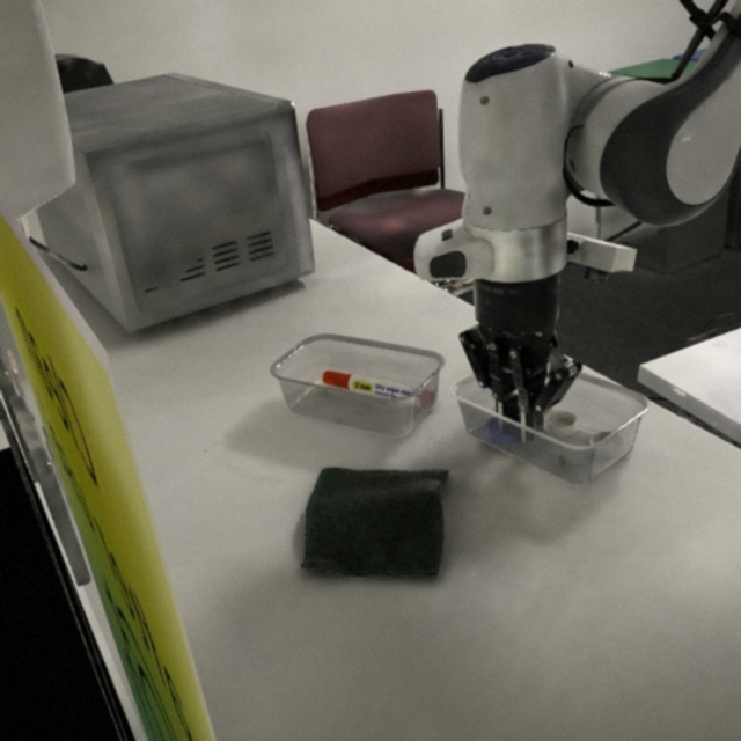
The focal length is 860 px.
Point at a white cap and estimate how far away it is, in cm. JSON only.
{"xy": [554, 423], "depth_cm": 86.0}
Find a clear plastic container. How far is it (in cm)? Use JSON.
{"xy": [581, 459], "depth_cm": 74.6}
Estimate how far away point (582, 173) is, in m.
0.694
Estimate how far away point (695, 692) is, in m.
0.569
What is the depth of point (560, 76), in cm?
66.5
